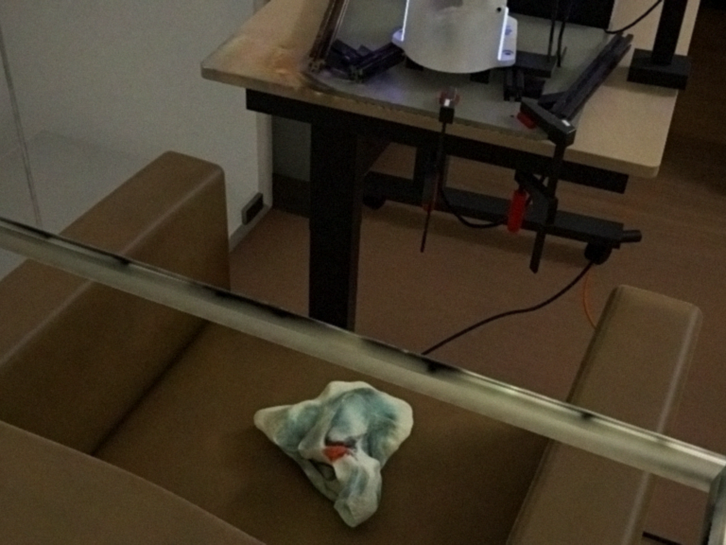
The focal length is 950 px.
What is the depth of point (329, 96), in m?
1.394
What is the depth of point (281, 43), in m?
1.519
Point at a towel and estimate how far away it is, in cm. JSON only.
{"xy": [343, 458], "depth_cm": 112.6}
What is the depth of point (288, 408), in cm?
122.2
